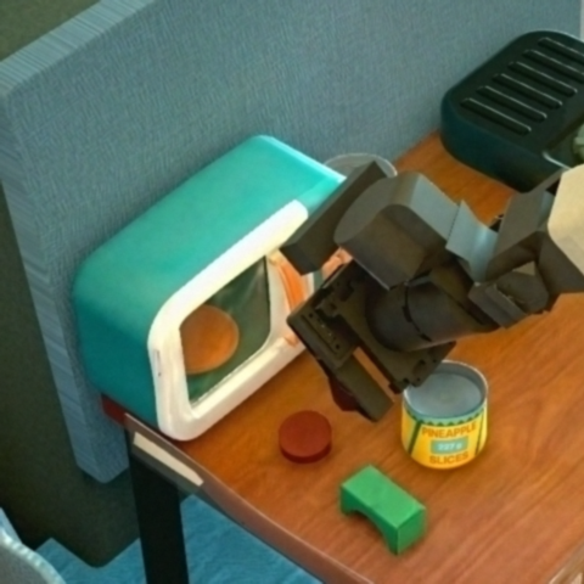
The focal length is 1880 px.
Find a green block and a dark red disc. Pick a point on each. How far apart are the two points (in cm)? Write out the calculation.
Green block: pixel (385, 497), depth ≈ 136.8 cm
Dark red disc: pixel (308, 436), depth ≈ 143.3 cm
Gap across the image ≈ 7.1 cm
Depth gap = 143.3 − 136.8 = 6.5 cm
Distance = √(gap across the image² + depth gap²) = √(7.1² + 6.5²) = 9.6 cm
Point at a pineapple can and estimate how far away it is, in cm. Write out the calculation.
Location: (456, 421)
Opposite edges: (402, 413), (486, 416)
Span in pixels = √((486 − 402)² + (416 − 413)²) = 84 px
Real span ≈ 6.3 cm
Distance from the camera = focal length × real span / span in pixels = 1880 × 6.3 / 84 = 141.0 cm
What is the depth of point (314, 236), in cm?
127.6
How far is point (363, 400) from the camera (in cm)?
134.1
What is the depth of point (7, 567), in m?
1.325
